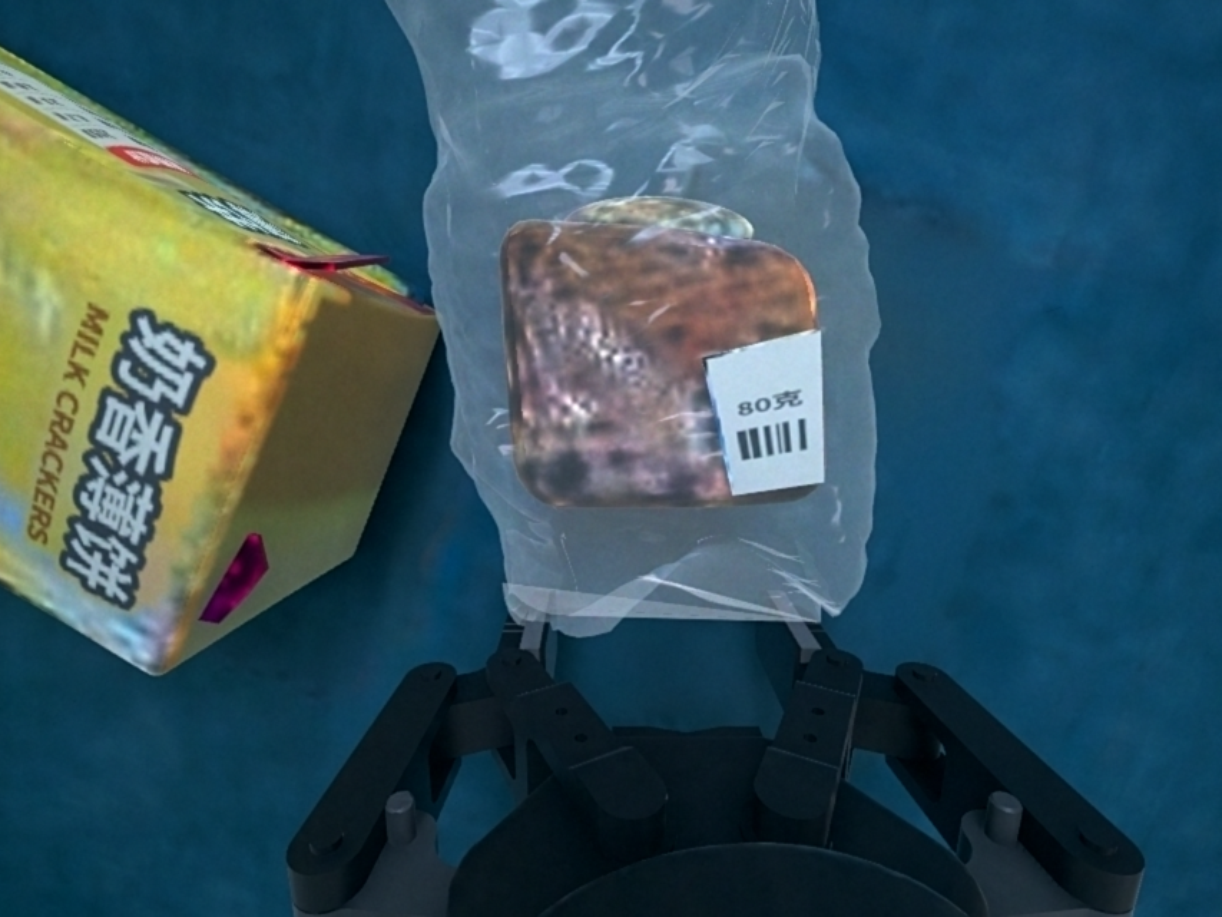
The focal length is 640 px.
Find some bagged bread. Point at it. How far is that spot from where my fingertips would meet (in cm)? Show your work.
Where the fingertips would meet: at (657, 620), depth ~ 20.0 cm
Bagged bread: at (691, 162), depth ~ 12.8 cm
Forward = object depth - fingertip depth = 12.8 - 20.0 = -7.2 cm
Right of the fingertips ~ 0.0 cm
Down from the fingertips ~ -11.0 cm
Straight-line distance = sqrt(forward**2 + right**2 + down**2) = sqrt((-7.2)**2 + 0.0**2 + (-11.0)**2) = 13.1 cm
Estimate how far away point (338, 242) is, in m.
0.187
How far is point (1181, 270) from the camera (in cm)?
18.8
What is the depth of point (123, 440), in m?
0.134
